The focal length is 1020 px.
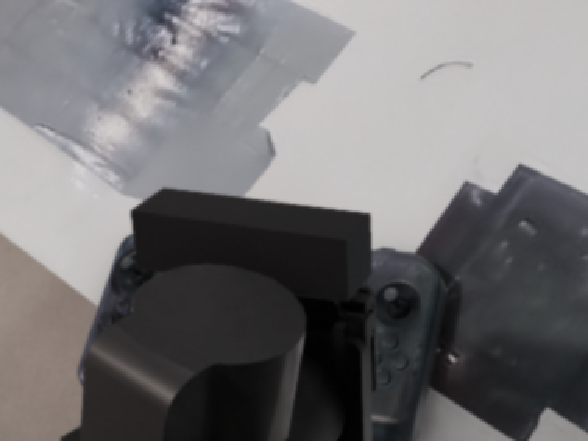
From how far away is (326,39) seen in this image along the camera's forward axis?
73.8 cm

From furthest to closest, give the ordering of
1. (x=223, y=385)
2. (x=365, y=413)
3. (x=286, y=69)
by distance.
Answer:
(x=286, y=69) > (x=365, y=413) > (x=223, y=385)

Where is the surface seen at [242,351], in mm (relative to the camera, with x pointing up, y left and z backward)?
(-41, 16, -318)

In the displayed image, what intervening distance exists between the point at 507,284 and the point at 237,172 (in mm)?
207

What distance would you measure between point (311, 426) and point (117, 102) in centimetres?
42.5

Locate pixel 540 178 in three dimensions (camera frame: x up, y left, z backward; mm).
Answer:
(27, -155, -638)

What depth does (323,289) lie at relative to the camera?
1.233 feet

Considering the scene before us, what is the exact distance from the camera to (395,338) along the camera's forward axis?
58.8 centimetres

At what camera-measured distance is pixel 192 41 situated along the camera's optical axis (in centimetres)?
77.6

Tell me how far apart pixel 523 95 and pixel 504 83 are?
0.02 metres

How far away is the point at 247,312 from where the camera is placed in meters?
0.34

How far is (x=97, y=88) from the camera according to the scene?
0.78 m

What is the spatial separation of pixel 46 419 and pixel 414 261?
1.07 meters

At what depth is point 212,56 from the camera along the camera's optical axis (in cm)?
76.3

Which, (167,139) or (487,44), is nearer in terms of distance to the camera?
(487,44)

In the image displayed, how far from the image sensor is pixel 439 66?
698mm

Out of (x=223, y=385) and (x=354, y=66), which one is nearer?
(x=223, y=385)

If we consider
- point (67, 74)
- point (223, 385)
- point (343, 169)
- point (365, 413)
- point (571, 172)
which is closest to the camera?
point (223, 385)

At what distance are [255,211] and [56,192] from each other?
1.288ft

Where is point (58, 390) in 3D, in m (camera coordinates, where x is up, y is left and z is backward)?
(-0.257, 0.356, -1.566)

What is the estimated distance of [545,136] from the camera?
2.133 feet

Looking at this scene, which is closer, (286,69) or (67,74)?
(286,69)

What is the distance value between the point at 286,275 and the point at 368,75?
35.9 cm
